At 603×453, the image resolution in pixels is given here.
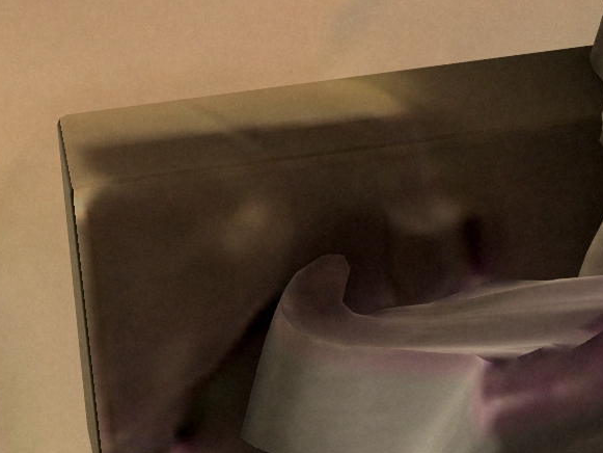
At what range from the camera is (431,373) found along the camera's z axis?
470 millimetres

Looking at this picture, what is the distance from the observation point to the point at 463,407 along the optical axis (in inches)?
17.97

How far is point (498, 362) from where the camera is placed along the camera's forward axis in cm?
45.0

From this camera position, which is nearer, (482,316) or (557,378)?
(557,378)

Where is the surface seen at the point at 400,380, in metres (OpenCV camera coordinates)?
(0.017, 0.026, 0.481)

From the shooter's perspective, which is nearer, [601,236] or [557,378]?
[557,378]

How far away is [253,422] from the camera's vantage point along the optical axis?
549 millimetres

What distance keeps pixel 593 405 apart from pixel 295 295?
101mm

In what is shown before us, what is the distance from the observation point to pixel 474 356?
0.454 meters

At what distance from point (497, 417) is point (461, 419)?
1.0 cm

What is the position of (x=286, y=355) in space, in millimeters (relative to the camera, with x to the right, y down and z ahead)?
(-3, 24, 532)

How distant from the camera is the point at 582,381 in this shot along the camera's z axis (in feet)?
1.487

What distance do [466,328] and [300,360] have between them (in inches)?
1.69

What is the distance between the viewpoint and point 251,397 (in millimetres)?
553

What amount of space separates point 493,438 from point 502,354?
14 mm

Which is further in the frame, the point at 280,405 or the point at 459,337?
the point at 280,405

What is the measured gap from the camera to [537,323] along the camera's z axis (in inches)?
18.73
